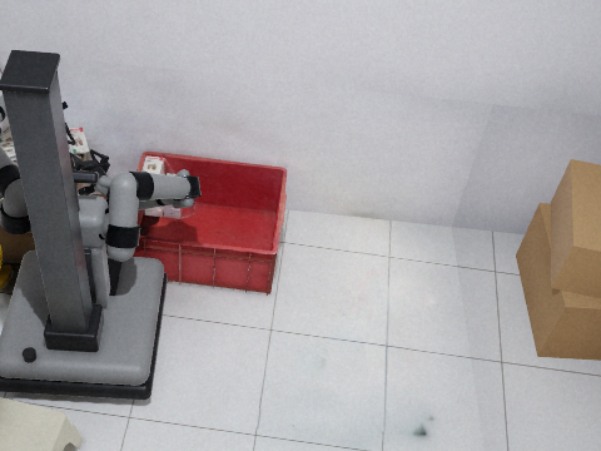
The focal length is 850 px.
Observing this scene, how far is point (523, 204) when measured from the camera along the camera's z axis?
324.3 centimetres

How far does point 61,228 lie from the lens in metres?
2.182

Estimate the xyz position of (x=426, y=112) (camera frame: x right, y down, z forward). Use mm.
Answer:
(434, -391, 2938)

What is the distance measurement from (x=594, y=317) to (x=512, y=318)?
344 millimetres

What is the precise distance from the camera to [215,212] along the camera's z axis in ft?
10.717

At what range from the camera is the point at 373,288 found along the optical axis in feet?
10.210

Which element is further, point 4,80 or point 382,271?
point 382,271

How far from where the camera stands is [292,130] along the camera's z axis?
9.940 feet

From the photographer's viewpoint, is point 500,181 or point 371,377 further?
point 500,181

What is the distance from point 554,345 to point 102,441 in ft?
5.040

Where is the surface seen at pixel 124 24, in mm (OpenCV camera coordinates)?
(-567, -648, 2730)

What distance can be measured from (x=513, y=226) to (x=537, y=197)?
173 millimetres

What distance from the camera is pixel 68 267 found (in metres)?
2.303

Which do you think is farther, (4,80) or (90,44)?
(90,44)

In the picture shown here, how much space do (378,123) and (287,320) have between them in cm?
76.1

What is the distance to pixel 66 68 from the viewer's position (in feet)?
9.430

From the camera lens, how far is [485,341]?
9.861 ft
